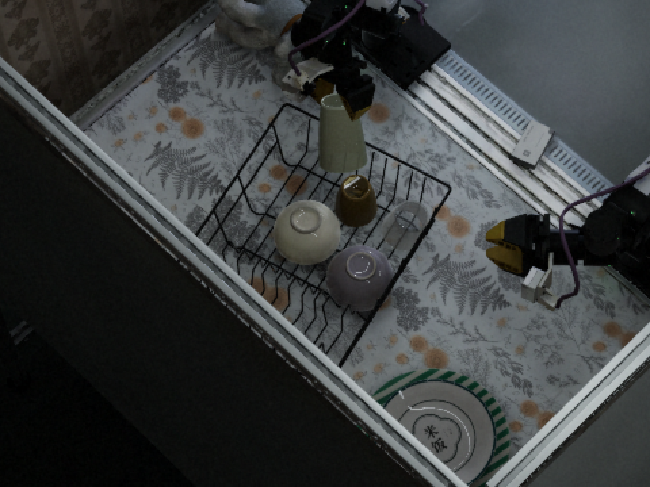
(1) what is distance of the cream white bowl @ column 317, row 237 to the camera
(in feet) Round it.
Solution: That's 12 feet.
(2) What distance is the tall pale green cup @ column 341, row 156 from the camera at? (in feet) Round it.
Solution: Roughly 11 feet.
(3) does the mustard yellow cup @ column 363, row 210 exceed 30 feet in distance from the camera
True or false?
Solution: false
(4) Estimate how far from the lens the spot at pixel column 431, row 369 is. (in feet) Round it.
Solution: Maybe 11 feet.
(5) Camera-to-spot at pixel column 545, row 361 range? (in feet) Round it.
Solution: The spot at pixel column 545, row 361 sits about 11 feet away.
